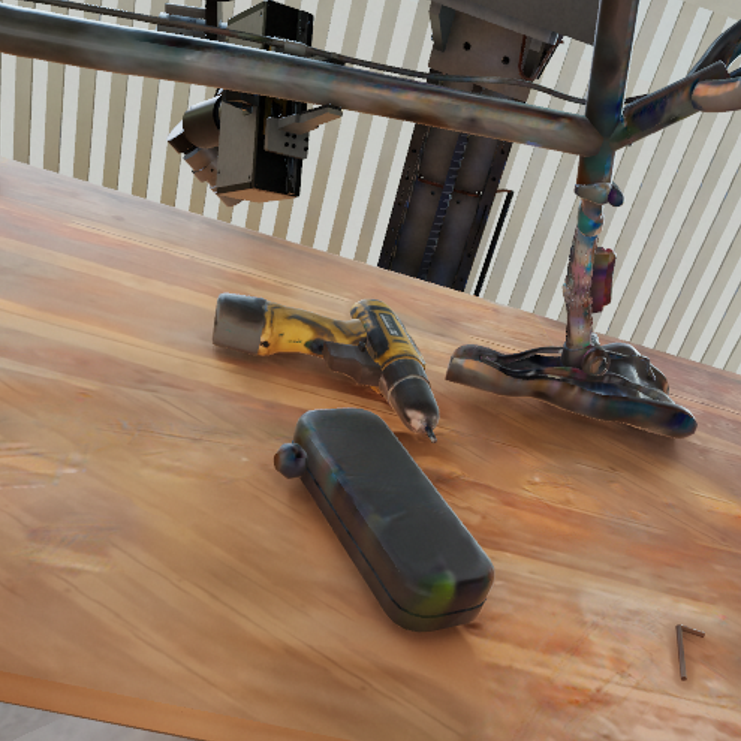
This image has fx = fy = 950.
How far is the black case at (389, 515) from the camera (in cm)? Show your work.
Real size ≈ 8.7 cm
Edge pixels: (345, 549), (432, 483)
Size in the image = √((432 − 345)² + (549 − 483)²) = 109 px
Depth = focal length × real size / size in the image = 950 × 8.7 / 109 = 75.8 cm
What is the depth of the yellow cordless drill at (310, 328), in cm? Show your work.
Real size ≈ 20.2 cm
Edge pixels: (231, 293), (429, 381)
Size in the image = √((429 − 231)² + (381 − 293)²) = 217 px
Depth = focal length × real size / size in the image = 950 × 20.2 / 217 = 88.4 cm
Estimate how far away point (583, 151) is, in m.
0.807
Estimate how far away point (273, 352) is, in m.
0.892
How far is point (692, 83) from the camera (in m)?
0.789
